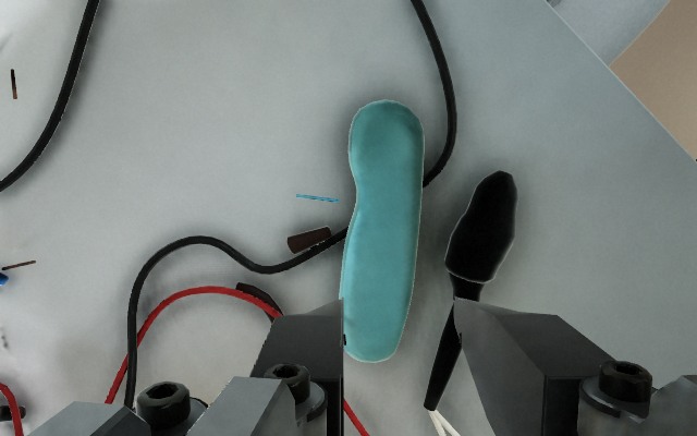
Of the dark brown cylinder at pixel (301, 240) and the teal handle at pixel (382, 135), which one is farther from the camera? dark brown cylinder
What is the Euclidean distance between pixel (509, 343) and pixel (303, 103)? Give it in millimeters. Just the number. 123
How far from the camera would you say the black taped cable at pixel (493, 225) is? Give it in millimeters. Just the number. 159
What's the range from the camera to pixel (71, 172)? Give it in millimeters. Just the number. 179
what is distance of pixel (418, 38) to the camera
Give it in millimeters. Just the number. 168
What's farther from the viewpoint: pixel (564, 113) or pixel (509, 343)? pixel (564, 113)
